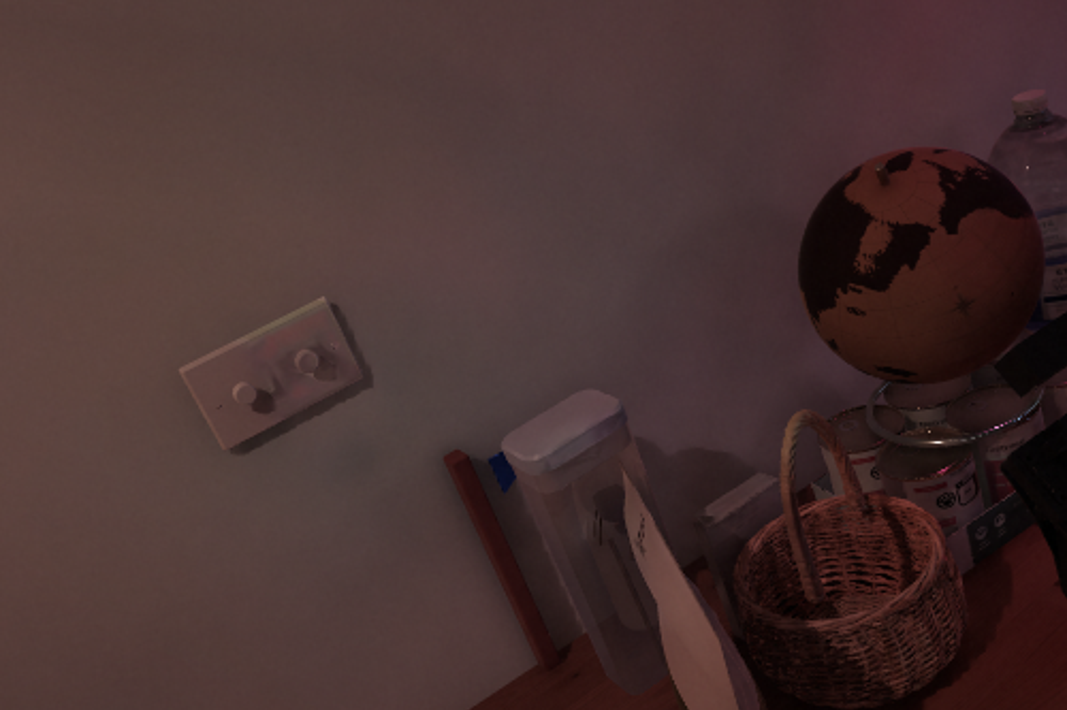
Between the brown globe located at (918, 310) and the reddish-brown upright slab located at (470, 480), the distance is 47.3 centimetres.
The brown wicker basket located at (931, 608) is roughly 22.3 centimetres across.
